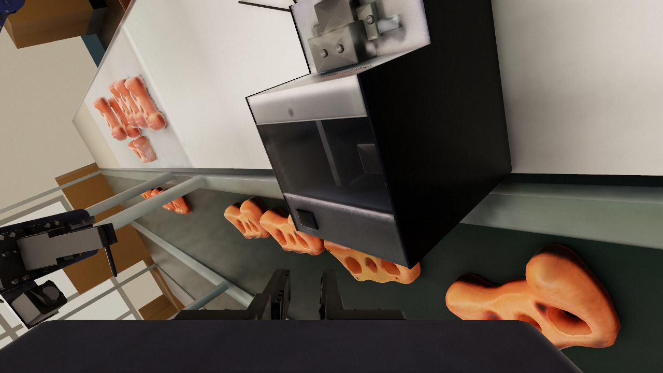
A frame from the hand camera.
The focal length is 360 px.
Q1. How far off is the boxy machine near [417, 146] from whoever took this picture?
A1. 212 millimetres

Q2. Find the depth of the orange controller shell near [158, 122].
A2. 917 millimetres

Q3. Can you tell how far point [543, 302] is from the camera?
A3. 297 millimetres

